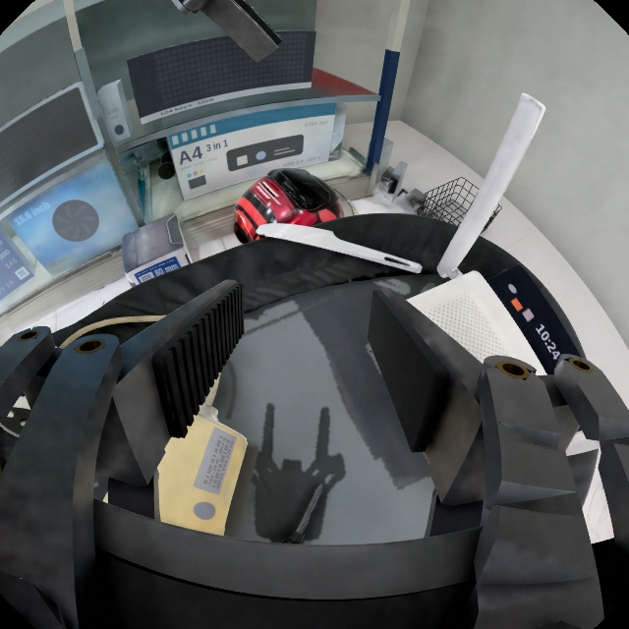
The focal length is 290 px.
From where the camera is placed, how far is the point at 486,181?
0.16 metres

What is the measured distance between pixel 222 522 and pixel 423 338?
0.14 metres

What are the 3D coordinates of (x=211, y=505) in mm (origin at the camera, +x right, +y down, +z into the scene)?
(-49, 91, 111)

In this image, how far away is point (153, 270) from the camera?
0.59 metres

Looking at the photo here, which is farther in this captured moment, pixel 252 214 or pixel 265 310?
pixel 252 214

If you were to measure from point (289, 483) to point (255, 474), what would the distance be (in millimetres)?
23

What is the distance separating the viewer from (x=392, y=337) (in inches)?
3.05

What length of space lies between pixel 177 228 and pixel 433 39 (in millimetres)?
1491

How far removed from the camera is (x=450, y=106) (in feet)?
3.50

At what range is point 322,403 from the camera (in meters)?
0.19

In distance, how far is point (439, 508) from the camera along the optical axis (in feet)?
0.14

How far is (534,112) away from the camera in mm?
99

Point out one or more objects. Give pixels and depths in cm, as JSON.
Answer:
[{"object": "black screwdriver", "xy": [296, 537], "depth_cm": 13.6}, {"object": "white spatula", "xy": [308, 237], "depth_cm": 25.3}]

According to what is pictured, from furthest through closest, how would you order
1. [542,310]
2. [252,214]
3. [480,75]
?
1. [480,75]
2. [252,214]
3. [542,310]

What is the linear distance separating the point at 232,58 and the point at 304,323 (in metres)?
0.69

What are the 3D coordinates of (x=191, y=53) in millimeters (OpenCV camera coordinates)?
(-277, -586, 421)

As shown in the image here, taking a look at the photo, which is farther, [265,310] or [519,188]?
[519,188]

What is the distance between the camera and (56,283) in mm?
573
